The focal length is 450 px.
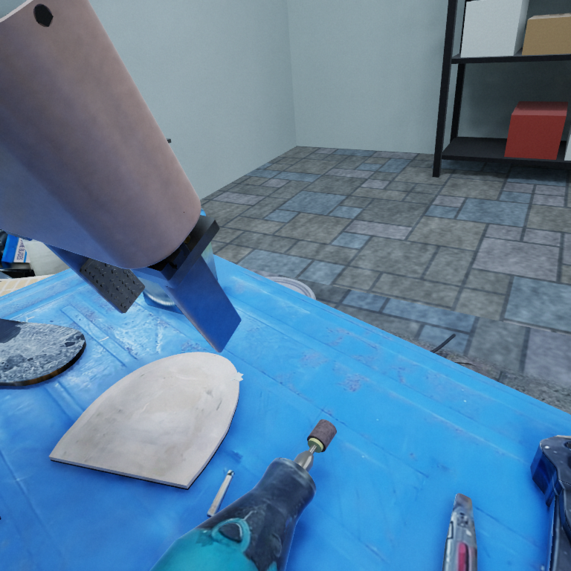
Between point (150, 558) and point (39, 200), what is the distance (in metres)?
0.176

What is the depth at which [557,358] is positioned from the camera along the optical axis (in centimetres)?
101.6

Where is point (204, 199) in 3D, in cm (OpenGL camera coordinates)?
(-38.4, 40.5, -211.1)

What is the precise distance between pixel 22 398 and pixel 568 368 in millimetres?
1055

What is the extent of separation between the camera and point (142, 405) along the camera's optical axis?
0.989 feet

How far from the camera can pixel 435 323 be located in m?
1.161

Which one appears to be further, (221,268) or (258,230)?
(258,230)

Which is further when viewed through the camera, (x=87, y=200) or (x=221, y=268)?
(x=221, y=268)

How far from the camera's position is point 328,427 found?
23.8cm

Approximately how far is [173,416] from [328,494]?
112 mm

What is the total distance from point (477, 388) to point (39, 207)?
27.3 centimetres

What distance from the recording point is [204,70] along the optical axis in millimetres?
1971

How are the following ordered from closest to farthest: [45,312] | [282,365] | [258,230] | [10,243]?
[282,365]
[45,312]
[10,243]
[258,230]

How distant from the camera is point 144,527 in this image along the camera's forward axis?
23.4 centimetres

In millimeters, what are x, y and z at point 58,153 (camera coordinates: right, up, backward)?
(-71, 42, -141)

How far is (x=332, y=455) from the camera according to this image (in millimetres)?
262

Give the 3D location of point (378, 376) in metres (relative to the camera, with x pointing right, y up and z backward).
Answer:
(0.065, -0.064, -0.314)

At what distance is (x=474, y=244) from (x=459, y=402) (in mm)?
1353

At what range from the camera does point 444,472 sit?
0.247 metres

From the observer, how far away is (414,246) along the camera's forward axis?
1537 mm

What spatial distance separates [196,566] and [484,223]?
5.578 feet

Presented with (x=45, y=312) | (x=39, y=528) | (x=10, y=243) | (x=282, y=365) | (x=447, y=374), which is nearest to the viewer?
(x=39, y=528)

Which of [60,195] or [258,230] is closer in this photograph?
[60,195]
